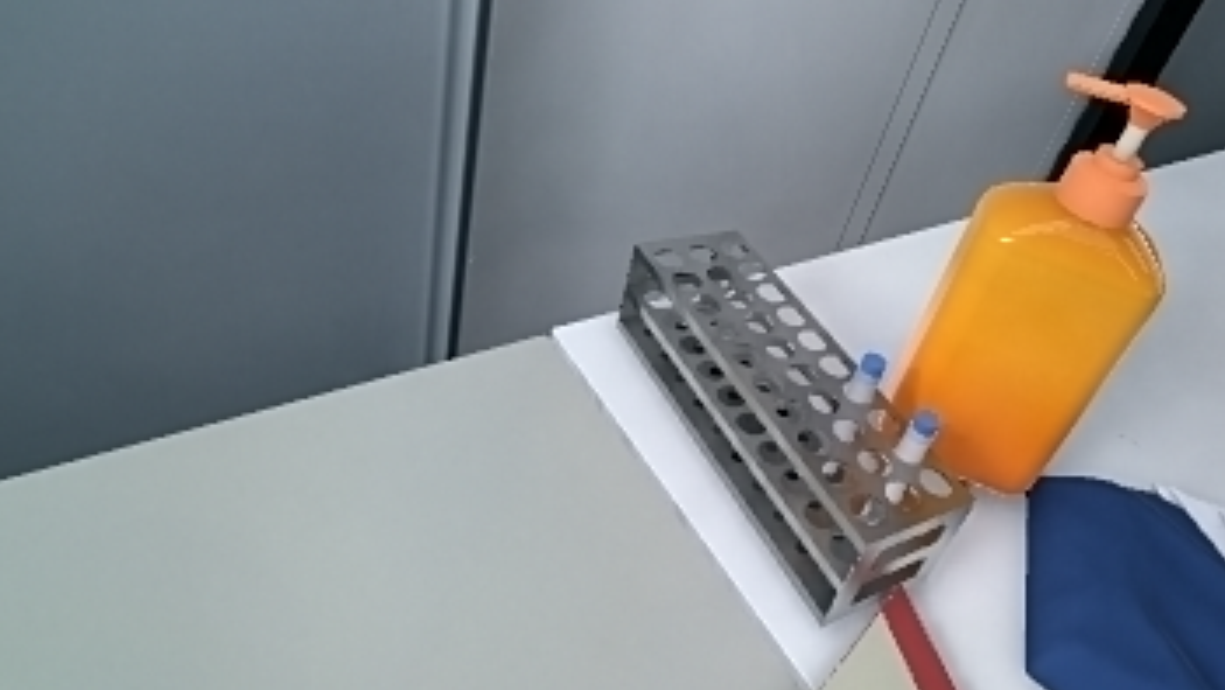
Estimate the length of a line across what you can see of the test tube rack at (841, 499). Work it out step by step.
Physical size ≈ 27.8 cm
Edges: (676, 238), (912, 584)
Size in the image = √((912 − 676)² + (584 − 238)²) = 419 px
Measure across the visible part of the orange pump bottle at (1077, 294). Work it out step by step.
Physical size ≈ 11.9 cm
Edges: (970, 223), (1136, 334)
Size in the image = √((1136 − 970)² + (334 − 223)²) = 200 px
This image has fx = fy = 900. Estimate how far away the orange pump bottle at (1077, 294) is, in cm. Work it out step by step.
Distance = focal length × physical size ÷ size in the image = 900 × 11.9 ÷ 200 = 53.5 cm
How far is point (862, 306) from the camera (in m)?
0.779
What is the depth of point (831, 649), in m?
0.507
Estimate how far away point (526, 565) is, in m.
0.501
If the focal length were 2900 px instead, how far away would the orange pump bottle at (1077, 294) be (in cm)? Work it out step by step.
Distance = focal length × physical size ÷ size in the image = 2900 × 11.9 ÷ 200 = 172.6 cm
